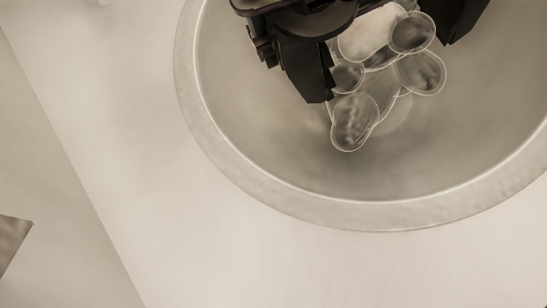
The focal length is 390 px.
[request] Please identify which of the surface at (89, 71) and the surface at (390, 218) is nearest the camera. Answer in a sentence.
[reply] The surface at (390, 218) is closer.
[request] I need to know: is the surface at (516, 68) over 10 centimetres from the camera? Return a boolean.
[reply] true
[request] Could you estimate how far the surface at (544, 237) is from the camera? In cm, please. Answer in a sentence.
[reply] The camera is 12.1 centimetres from the surface at (544, 237).
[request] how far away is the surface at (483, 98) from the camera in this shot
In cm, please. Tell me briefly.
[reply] Close to 17.8 centimetres.
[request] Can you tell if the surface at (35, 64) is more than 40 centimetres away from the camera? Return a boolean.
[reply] false
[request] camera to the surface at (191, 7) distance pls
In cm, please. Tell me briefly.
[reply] 17.3 centimetres.
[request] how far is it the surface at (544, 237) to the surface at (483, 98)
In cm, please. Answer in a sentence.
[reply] My estimate is 7.8 centimetres.
